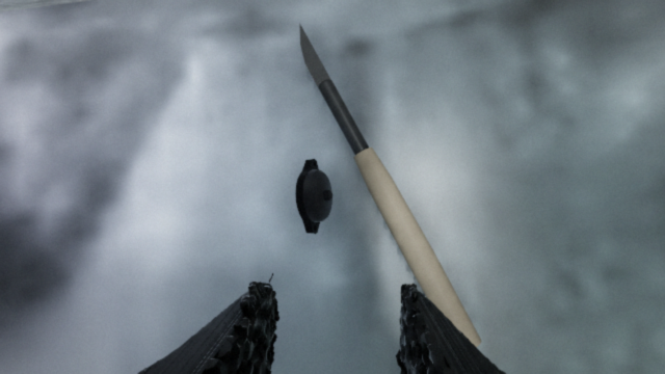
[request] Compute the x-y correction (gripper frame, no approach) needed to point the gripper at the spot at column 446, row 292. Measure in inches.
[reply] 1.4 inches to the right, 0.9 inches down
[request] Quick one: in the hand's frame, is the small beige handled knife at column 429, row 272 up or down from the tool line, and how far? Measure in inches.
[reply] 0.7 inches down
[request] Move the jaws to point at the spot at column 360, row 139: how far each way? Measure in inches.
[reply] 0.2 inches to the right, 0.8 inches up
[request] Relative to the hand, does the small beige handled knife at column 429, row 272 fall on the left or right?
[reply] right
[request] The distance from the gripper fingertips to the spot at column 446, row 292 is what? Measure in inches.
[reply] 2.1 inches
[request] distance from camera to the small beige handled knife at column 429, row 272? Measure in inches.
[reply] 5.4 inches
